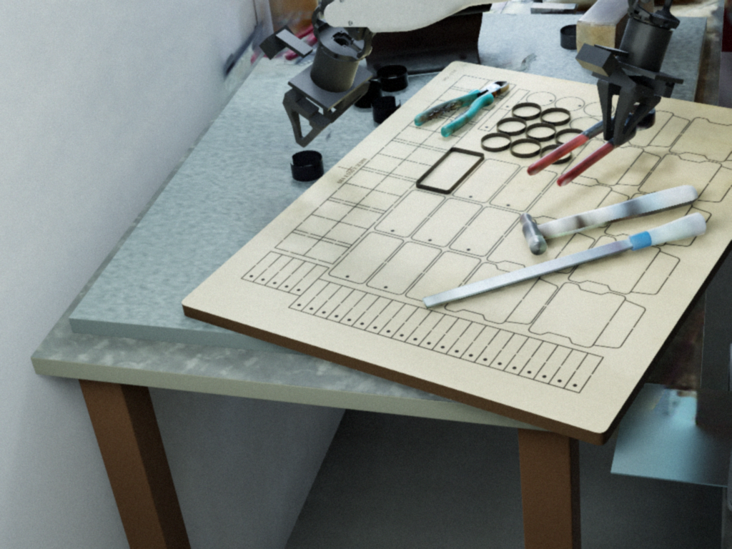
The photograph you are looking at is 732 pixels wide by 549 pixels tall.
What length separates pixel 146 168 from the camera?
6.114 ft

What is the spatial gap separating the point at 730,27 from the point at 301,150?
2.751ft

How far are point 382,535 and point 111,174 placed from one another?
1079 mm

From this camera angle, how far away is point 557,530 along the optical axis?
5.132 feet

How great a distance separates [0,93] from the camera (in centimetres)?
150.0

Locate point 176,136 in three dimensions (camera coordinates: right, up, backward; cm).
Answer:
(-28.2, 20.6, -194.9)

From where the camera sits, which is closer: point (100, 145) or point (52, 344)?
point (52, 344)

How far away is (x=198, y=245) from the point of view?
5.654ft

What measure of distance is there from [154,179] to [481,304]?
1.966 feet

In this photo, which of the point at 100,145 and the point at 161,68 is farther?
the point at 161,68

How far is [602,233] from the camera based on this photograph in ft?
5.287

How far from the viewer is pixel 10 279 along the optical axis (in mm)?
1550

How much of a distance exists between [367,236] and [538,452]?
0.359 metres

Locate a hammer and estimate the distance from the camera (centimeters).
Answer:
[670,202], 162.2 centimeters

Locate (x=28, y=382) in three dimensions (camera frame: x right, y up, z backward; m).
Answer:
(-0.413, -0.133, -1.607)

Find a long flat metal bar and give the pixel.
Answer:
(675, 231)

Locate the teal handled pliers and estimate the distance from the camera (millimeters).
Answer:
(430,114), 1883 millimeters

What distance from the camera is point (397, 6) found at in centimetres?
153.0

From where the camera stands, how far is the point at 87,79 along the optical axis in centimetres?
168.7

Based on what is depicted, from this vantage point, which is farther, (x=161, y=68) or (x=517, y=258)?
(x=161, y=68)

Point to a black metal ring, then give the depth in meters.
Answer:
(317, 171), 1.822 meters
